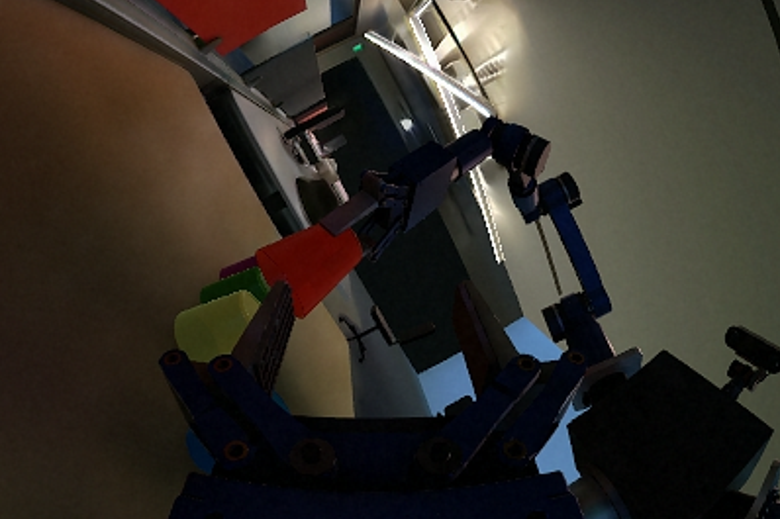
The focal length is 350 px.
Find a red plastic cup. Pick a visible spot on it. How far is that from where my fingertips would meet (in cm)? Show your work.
Where the fingertips would meet: at (374, 290), depth ≈ 16.7 cm
Red plastic cup: at (314, 251), depth ≈ 30.8 cm
Ahead = object depth - fingertip depth = 30.8 - 16.7 = 14.1 cm
Right of the fingertips ≈ -5.2 cm
Down from the fingertips ≈ -1.5 cm
Straight-line distance = √(ahead² + right² + down²) = √(14.1² + (-5.2)² + (-1.5)²) = 15.1 cm
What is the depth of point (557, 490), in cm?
5.2
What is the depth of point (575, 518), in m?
0.04
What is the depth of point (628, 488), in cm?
31.8
